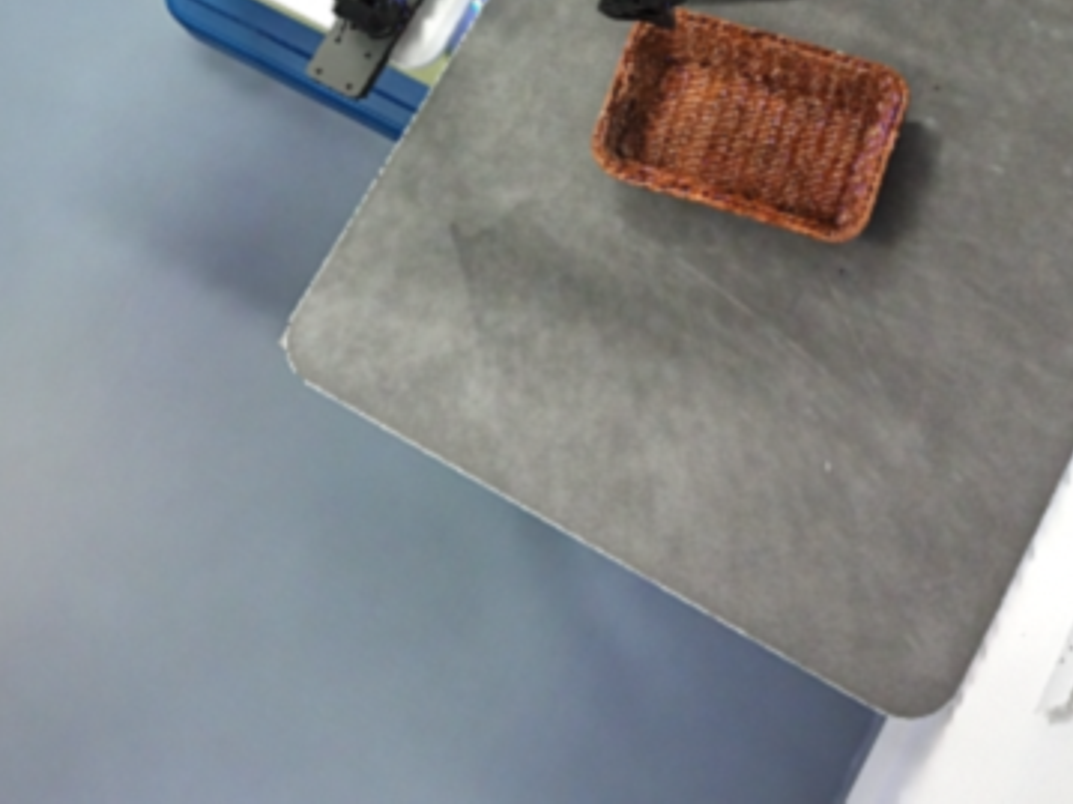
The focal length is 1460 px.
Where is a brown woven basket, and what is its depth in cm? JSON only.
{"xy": [638, 150], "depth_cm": 153.5}
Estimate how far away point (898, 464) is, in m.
1.419
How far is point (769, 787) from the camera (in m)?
2.052
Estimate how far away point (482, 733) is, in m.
2.120
